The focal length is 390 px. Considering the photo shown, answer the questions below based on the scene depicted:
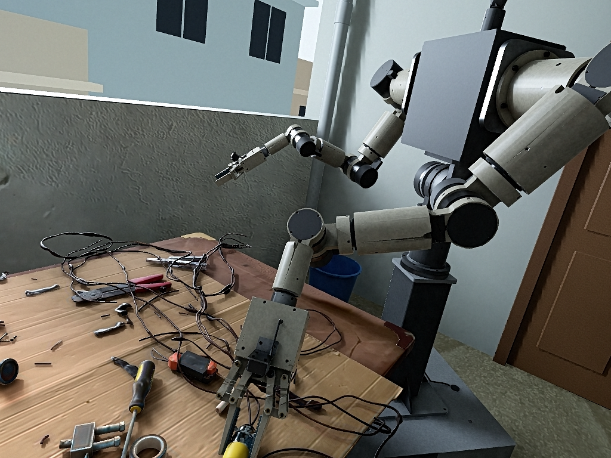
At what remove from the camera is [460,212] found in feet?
1.93

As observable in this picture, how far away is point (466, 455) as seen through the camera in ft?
3.43

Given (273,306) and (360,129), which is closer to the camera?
(273,306)

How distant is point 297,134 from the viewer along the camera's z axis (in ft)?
4.16

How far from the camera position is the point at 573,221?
1.71 meters

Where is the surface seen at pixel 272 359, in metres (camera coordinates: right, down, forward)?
(-0.043, 0.171, 0.511)

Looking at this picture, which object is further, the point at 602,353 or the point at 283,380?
the point at 602,353

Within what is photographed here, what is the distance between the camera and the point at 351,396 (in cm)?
62.3

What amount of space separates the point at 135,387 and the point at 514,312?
1831mm

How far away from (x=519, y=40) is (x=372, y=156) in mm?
649

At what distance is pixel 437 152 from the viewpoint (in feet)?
3.07

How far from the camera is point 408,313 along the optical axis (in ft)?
3.52

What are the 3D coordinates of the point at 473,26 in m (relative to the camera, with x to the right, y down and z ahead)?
(0.774, -0.934, 1.809)

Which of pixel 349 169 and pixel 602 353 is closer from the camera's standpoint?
pixel 349 169

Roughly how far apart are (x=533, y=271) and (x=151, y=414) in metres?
1.79

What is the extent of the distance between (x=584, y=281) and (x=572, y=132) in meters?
1.49

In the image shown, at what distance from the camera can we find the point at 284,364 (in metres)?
0.51
